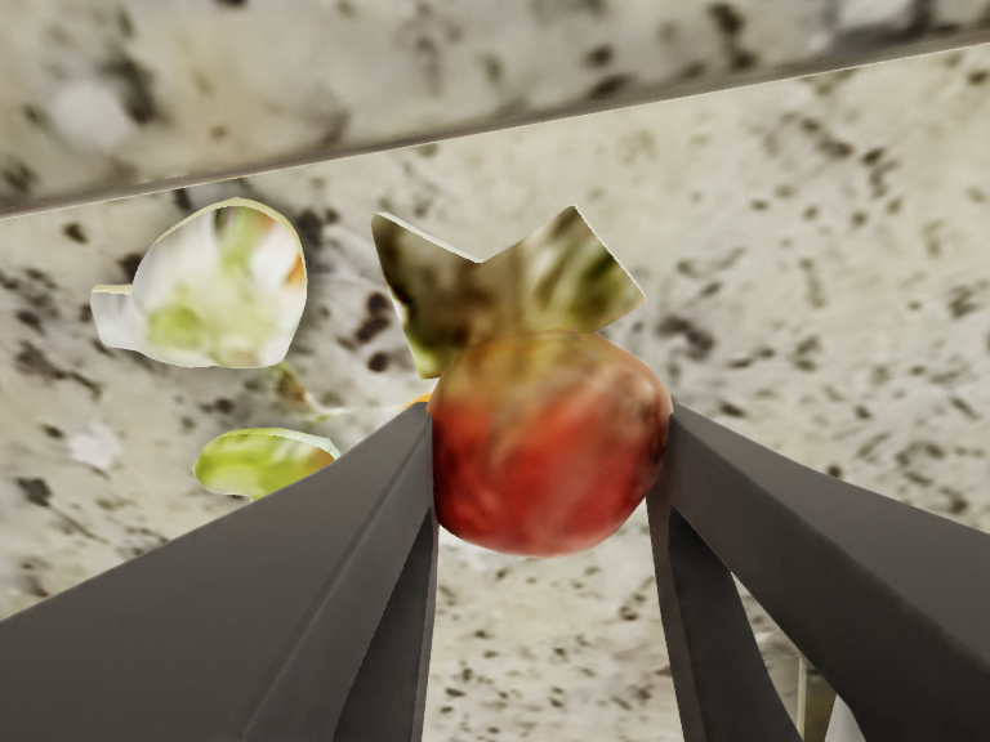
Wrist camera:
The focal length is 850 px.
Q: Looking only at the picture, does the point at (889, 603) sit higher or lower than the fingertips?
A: lower
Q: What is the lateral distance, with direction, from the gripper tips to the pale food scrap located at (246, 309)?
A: 1.9in to the left
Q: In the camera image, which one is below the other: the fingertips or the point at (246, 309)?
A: the fingertips
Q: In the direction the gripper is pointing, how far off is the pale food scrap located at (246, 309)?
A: 1.6in
